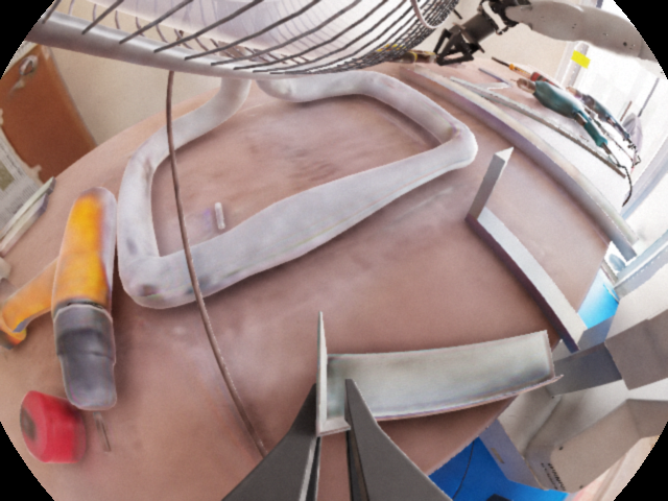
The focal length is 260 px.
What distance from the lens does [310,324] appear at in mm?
164

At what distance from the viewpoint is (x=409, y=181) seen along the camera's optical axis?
0.654ft

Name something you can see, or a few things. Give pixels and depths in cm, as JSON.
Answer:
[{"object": "teal corded drill", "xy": [565, 105], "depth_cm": 36.7}, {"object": "electric fan", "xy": [260, 42], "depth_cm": 6.1}, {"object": "orange cordless drill", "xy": [80, 285], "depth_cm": 12.2}, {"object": "silver bracket", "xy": [483, 367], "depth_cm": 13.2}, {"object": "thin brown cord", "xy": [205, 316], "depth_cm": 12.7}, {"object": "grey metal channel", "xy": [498, 99], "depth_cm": 37.3}]

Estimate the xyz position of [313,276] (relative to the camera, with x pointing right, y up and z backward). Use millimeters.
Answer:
(-14, -18, -183)

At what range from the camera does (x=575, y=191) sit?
230 millimetres

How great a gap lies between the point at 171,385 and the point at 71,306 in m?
0.092

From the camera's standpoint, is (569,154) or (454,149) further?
(569,154)

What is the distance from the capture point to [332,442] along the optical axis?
0.403 feet

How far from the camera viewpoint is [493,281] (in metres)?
0.178

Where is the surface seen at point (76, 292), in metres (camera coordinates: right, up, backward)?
(-0.183, -0.030, -0.117)

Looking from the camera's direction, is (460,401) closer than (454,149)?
Yes

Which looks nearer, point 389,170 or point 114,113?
point 389,170

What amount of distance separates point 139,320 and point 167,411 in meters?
0.076

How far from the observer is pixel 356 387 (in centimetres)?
8.6

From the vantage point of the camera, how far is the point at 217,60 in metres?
0.064

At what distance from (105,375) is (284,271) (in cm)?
15.2

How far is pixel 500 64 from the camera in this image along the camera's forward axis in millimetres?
615

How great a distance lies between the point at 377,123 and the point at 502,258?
0.218 metres
